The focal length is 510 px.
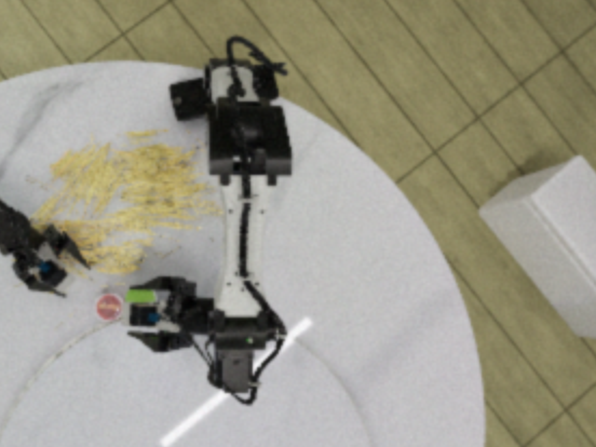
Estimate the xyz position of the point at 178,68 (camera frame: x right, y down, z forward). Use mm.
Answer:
(-238, -295, 970)

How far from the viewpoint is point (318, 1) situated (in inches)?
74.34

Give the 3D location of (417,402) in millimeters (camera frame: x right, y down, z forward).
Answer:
(218, 345, 991)

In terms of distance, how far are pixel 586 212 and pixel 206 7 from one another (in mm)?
1372

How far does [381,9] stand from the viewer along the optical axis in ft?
6.35

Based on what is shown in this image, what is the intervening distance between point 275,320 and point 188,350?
1.050ft

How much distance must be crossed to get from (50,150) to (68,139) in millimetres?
38

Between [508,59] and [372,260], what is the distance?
1344 millimetres

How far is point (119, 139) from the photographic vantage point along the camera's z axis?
0.93 m

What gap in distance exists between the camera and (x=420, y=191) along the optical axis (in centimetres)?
188.1

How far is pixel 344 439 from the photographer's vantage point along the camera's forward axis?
0.92m

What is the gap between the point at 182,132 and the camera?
95.6cm

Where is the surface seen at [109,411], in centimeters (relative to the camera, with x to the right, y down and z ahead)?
(-33.7, 33.4, 83.4)

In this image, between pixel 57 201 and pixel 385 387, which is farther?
pixel 385 387

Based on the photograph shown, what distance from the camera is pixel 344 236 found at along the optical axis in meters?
1.00

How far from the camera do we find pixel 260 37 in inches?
71.79

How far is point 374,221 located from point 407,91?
103.4cm

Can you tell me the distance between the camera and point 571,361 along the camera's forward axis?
75.71 inches

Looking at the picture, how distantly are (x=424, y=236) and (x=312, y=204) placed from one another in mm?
229
